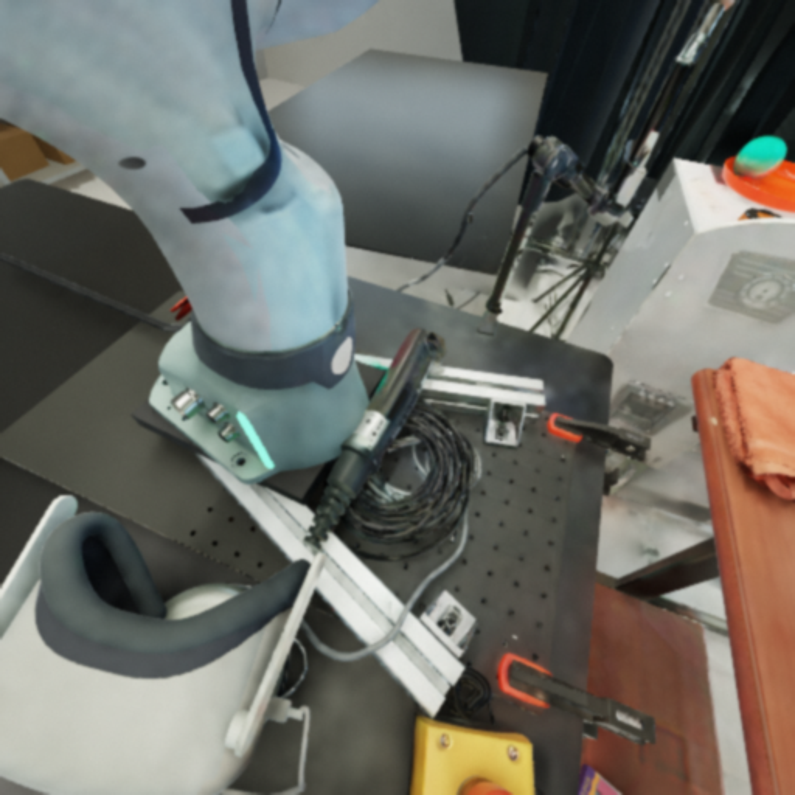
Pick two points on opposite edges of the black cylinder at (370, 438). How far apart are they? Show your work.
Physical span ≈ 25.4 cm
Endpoints: (307, 545), (434, 332)
Span in pixels = √((434 - 307)² + (545 - 332)²) = 248 px
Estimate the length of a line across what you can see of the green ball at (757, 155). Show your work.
Physical span ≈ 6.4 cm
Endpoints: (746, 144), (773, 171)
Span in pixels = √((773 - 746)² + (171 - 144)²) = 38 px
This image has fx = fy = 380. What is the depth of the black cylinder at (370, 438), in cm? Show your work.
Distance from the camera = focal length · physical span / span in pixels = 380 · 25.4 / 248 = 38.9 cm
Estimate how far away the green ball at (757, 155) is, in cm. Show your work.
Distance from the camera = focal length · physical span / span in pixels = 380 · 6.4 / 38 = 64.0 cm
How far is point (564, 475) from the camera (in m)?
0.42
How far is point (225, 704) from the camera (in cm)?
20.2
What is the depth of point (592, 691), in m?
0.84
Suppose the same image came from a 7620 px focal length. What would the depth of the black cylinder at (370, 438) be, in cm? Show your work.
Distance from the camera = focal length · physical span / span in pixels = 7620 · 25.4 / 248 = 780.4 cm
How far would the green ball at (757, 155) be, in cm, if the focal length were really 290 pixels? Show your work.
Distance from the camera = focal length · physical span / span in pixels = 290 · 6.4 / 38 = 48.8 cm
